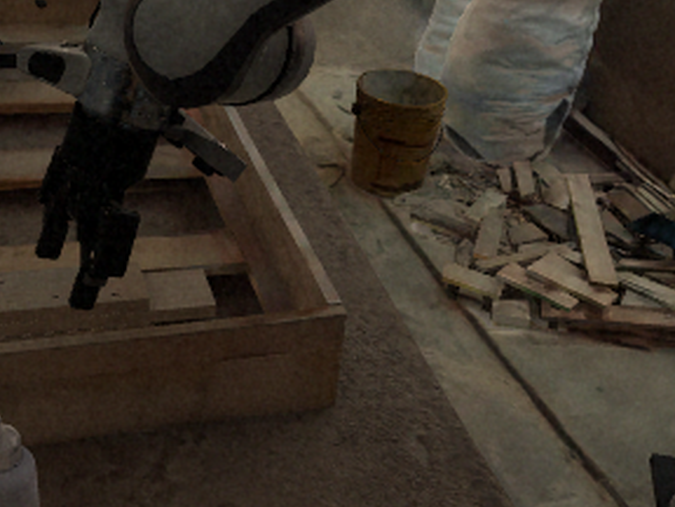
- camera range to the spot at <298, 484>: 0.992 m
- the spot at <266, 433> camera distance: 1.051 m
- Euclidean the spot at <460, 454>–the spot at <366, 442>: 0.102 m
